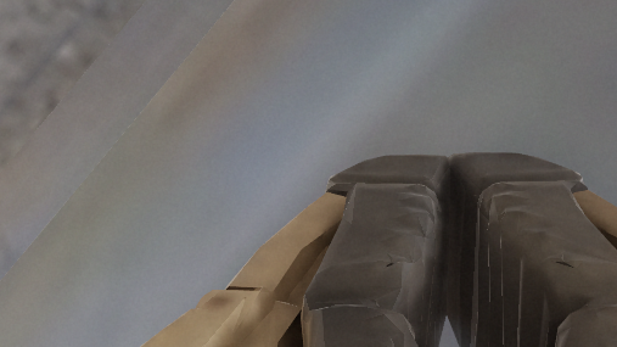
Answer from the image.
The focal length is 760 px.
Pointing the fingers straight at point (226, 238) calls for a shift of 41 millimetres left and 26 millimetres down.
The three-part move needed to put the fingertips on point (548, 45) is 18 millimetres right, 15 millimetres up and 30 millimetres forward.
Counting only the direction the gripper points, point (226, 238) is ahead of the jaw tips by 32 millimetres.
